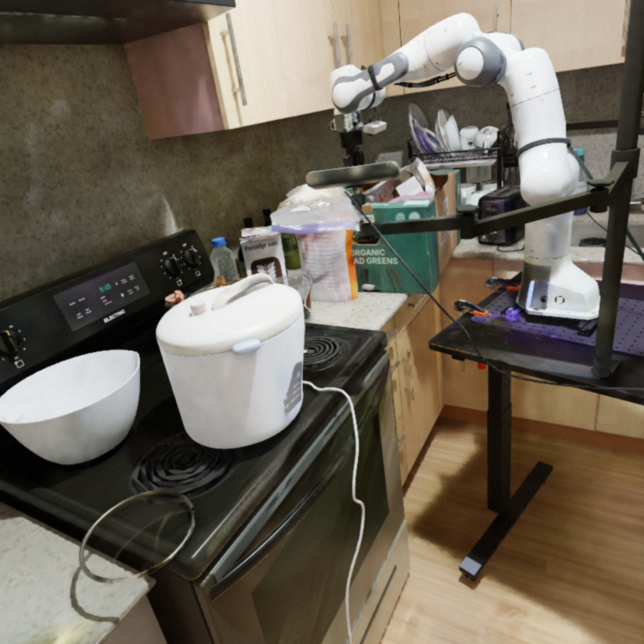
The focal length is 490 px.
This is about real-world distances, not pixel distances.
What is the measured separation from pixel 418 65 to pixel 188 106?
0.61 meters

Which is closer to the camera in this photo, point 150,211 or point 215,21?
point 215,21

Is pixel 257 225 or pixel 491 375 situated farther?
pixel 257 225

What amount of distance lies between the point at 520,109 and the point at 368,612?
4.428ft

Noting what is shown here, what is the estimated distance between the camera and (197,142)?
158.3 centimetres

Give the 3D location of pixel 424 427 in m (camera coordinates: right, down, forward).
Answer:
(0.428, 0.439, 2.047)

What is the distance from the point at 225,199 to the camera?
1725 millimetres

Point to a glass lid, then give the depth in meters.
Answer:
[153, 541], 0.728 meters

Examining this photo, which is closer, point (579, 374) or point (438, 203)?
point (579, 374)

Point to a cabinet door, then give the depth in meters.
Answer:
[246, 100], 1.258 meters

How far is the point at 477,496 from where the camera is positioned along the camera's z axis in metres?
1.93

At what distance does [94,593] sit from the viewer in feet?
2.44

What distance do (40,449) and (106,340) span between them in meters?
0.36

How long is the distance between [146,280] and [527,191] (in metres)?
0.97

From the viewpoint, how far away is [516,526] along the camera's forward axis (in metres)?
1.78

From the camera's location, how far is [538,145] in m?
1.14

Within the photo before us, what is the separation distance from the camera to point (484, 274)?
1.93 meters

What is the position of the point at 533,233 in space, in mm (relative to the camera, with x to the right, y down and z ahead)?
(540, -226, 1251)

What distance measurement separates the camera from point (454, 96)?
7.404ft

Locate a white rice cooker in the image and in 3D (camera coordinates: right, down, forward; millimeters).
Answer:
(223, 330), at (-166, 15, 829)

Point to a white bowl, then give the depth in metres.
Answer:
(104, 411), 0.907 metres
